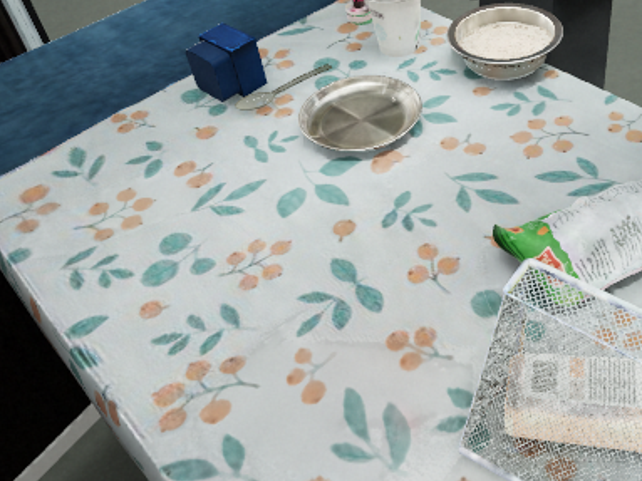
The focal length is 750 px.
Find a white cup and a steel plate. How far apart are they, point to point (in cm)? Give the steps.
White cup: pixel (399, 31), depth ≈ 89.7 cm
Steel plate: pixel (359, 103), depth ≈ 85.9 cm
Offset in the image plane ≈ 10.2 cm
Depth offset = 89.7 - 85.9 = 3.8 cm
Straight-line distance = √(offset in the image plane² + depth offset²) = √(10.2² + 3.8²) = 10.9 cm
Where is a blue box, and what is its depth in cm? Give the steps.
Position in the image: (233, 56)
Opposite edges: (214, 27), (236, 93)
Span in pixels = √((236 - 214)² + (93 - 27)²) = 70 px
Real span ≈ 8.4 cm
Depth = focal length × real span / span in pixels = 750 × 8.4 / 70 = 90.0 cm
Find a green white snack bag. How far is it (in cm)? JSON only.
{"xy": [637, 218], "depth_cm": 65.0}
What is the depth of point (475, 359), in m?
0.59
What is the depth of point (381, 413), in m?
0.56
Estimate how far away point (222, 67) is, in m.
0.85
